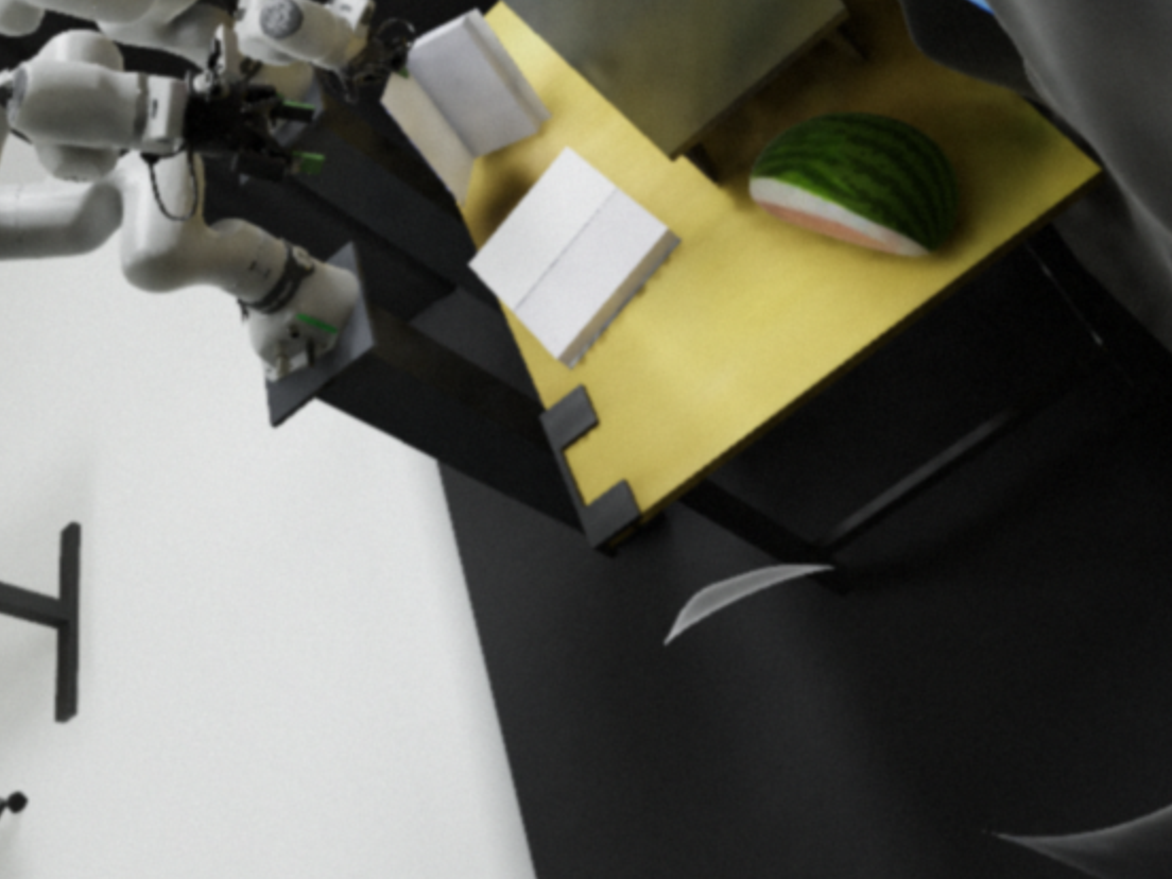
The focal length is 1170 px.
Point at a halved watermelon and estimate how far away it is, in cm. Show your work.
Position in the image: (892, 173)
Edges: (766, 145), (957, 209)
Span in the image = √((957 − 766)² + (209 − 145)²) = 201 px
Actual span ≈ 26.6 cm
Distance from the camera = focal length × actual span / span in the image = 1170 × 26.6 / 201 = 154.8 cm
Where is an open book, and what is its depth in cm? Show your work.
Position in the image: (544, 251)
Edges: (520, 318), (624, 193)
Span in the image = √((624 − 520)² + (318 − 193)²) = 163 px
Actual span ≈ 26.2 cm
Distance from the camera = focal length × actual span / span in the image = 1170 × 26.2 / 163 = 188.1 cm
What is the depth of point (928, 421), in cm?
220.3
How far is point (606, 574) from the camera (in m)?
2.533
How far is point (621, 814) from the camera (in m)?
2.270
